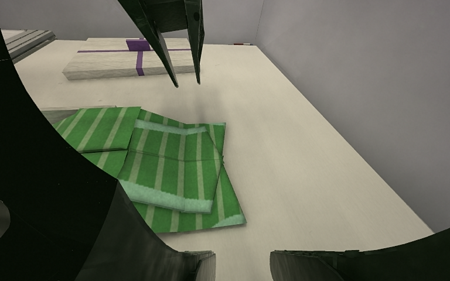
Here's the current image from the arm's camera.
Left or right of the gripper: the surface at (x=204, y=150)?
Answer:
left
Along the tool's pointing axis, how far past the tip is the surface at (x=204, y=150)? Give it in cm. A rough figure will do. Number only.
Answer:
14
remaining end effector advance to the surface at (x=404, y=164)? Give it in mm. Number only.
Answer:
143
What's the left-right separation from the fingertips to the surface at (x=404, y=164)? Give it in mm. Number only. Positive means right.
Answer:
+268
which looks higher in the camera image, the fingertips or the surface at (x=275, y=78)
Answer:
the surface at (x=275, y=78)
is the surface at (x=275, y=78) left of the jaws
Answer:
no
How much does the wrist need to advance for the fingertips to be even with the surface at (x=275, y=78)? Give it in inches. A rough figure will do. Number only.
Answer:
14
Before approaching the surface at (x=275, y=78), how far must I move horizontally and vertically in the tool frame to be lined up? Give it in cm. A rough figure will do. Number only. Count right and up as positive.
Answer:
[+14, +21]
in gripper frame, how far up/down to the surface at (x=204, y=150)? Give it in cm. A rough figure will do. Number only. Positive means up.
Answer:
+3
